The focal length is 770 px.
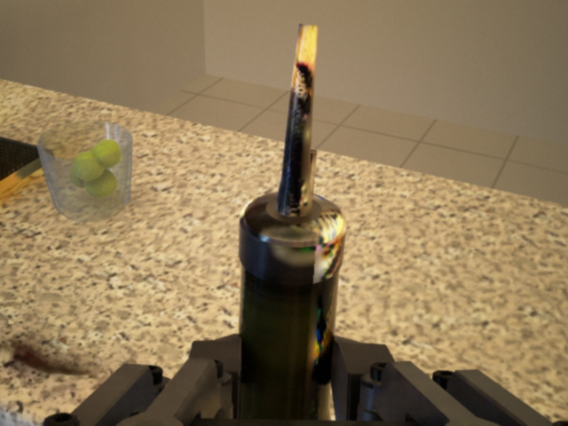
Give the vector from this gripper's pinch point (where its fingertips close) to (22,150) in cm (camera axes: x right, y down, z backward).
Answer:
(-28.5, -10.7, -59.9)

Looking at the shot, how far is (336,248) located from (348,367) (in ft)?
0.10

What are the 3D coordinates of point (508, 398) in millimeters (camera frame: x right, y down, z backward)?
(40, 33, -137)

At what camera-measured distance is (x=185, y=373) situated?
14.5 centimetres

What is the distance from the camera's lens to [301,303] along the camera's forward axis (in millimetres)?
194

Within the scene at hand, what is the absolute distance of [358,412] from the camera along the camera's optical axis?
0.549 ft

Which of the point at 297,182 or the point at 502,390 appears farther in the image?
the point at 297,182

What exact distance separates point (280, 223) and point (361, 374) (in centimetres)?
4.0

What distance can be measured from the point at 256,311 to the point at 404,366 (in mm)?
56

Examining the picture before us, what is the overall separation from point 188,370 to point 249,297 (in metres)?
0.05

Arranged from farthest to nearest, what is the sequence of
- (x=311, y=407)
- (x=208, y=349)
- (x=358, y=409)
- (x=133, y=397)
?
1. (x=311, y=407)
2. (x=208, y=349)
3. (x=358, y=409)
4. (x=133, y=397)

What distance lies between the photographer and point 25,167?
78.2 cm

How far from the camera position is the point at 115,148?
2.341ft

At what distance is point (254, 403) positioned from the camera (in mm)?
214

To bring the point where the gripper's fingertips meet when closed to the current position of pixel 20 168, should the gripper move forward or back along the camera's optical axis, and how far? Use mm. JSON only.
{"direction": "forward", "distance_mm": 564}

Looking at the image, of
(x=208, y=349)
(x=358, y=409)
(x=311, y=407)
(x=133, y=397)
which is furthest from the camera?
(x=311, y=407)

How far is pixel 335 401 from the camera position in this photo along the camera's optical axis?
0.667 feet

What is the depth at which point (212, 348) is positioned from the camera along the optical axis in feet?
0.62

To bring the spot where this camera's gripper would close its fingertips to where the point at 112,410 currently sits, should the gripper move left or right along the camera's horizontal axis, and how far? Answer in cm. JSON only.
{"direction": "left", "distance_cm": 2.9}

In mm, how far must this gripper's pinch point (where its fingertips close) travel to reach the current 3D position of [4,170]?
617

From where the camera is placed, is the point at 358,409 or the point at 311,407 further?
the point at 311,407

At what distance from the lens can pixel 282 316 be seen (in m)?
0.20

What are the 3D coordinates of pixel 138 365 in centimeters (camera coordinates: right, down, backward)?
(-2.8, 3.0, -14.9)

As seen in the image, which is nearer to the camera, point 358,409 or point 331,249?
point 358,409

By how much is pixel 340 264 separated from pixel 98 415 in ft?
0.29

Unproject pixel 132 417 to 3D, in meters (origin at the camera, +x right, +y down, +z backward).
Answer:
(-0.024, 0.033, -0.123)

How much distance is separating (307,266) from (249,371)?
4.0 cm
